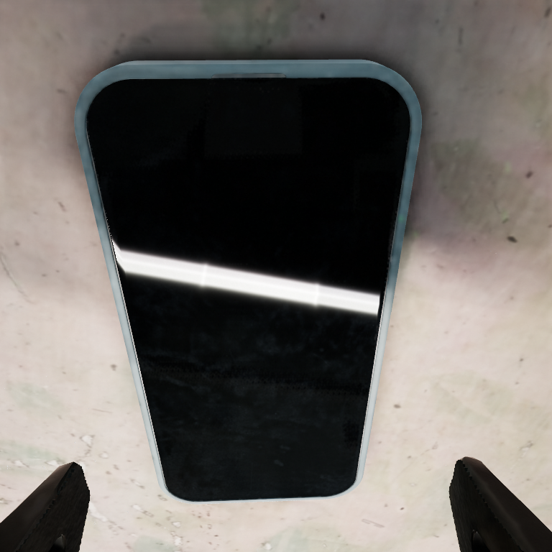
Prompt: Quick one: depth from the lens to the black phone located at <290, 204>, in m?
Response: approximately 0.102 m

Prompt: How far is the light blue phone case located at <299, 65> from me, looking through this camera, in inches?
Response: approximately 3.4 in

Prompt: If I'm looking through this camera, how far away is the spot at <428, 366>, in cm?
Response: approximately 14.8 cm

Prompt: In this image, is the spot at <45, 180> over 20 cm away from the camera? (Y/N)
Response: N

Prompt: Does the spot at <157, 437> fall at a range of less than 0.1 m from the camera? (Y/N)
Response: N

